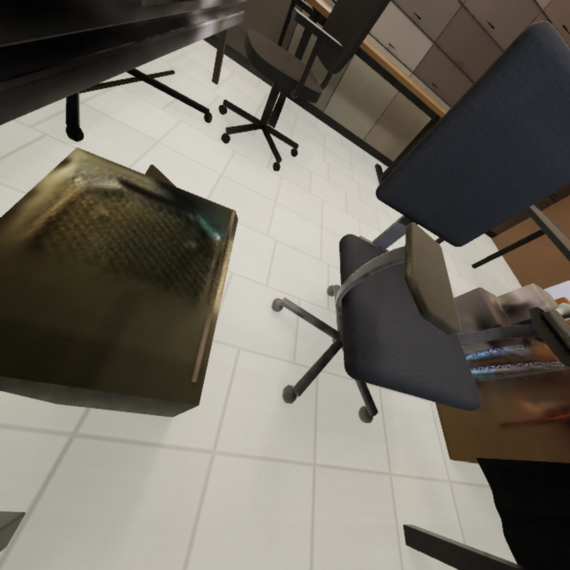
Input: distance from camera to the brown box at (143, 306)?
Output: 10.9 inches
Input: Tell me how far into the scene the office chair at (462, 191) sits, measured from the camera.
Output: 25.4 inches
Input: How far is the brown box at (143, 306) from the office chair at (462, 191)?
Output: 33.3 inches
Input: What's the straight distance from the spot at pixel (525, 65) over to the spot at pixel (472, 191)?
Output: 10.8 inches
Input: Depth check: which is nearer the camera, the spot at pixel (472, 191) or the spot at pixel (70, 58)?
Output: the spot at pixel (70, 58)
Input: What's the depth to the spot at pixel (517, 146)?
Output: 21.4 inches
